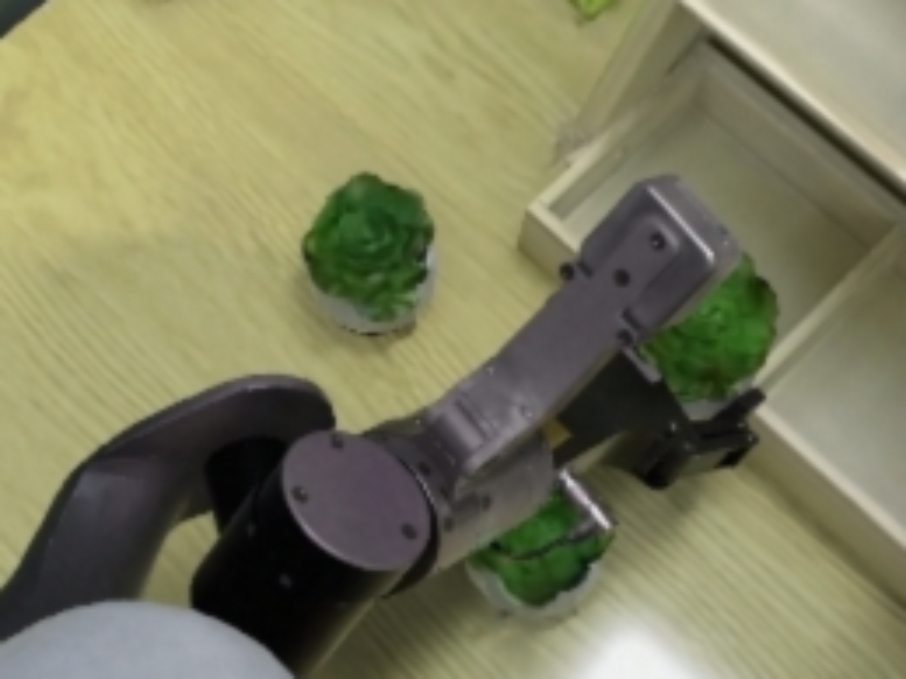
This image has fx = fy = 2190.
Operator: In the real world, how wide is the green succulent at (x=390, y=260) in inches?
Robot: 2.6
